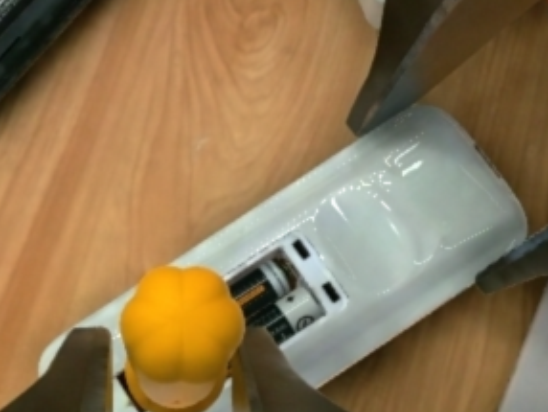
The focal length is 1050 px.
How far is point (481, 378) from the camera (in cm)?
28.5
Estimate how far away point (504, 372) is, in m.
0.28
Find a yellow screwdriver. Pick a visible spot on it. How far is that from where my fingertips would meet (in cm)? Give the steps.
Where the fingertips would meet: pixel (177, 406), depth ≈ 18.5 cm
Yellow screwdriver: pixel (196, 317), depth ≈ 13.4 cm
Forward = object depth - fingertip depth = 13.4 - 18.5 = -5.1 cm
Right of the fingertips ≈ 0.2 cm
Down from the fingertips ≈ -2.0 cm
Straight-line distance = √(forward² + right² + down²) = √((-5.1)² + 0.2² + (-2.0)²) = 5.5 cm
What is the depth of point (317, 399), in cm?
14.6
